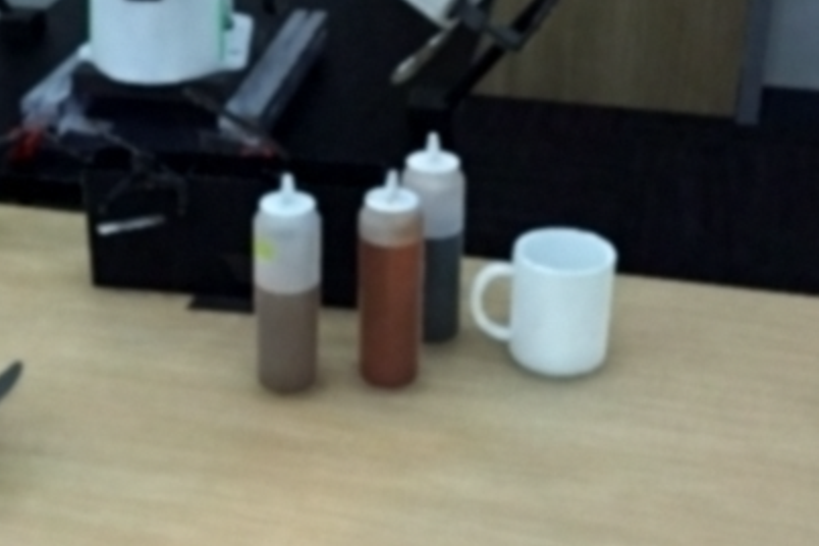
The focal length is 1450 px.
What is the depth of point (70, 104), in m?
1.562
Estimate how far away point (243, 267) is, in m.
1.226
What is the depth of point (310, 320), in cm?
108.6
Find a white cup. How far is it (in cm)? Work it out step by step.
Pixel: (575, 294)
Endpoints: (532, 370), (547, 230)
Span in pixels = sqrt((547 - 532)^2 + (370 - 230)^2) = 141 px
True span: about 11.2 cm
Distance = focal length * true span / span in pixels = 1450 * 11.2 / 141 = 115.2 cm
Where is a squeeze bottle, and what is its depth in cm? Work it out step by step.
Pixel: (394, 310)
Endpoints: (358, 299), (421, 299)
Span in pixels = 421 - 358 = 63 px
True span: about 4.7 cm
Distance = focal length * true span / span in pixels = 1450 * 4.7 / 63 = 108.2 cm
